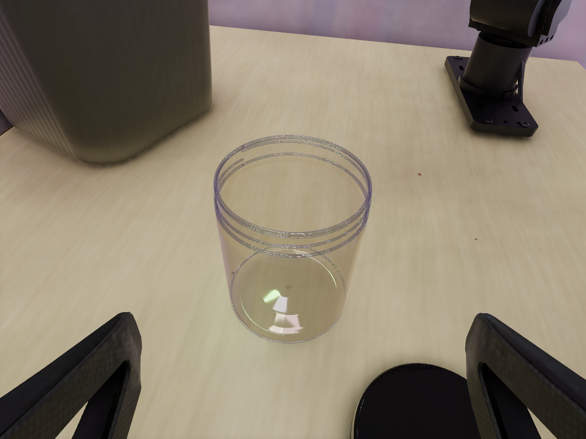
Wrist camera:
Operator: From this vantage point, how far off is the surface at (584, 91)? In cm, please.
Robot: 49.5 centimeters
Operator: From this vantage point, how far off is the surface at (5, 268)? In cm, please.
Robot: 25.3 centimeters
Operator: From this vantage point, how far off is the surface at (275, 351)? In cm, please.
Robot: 21.7 centimeters
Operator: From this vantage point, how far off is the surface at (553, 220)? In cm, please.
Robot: 30.7 centimeters
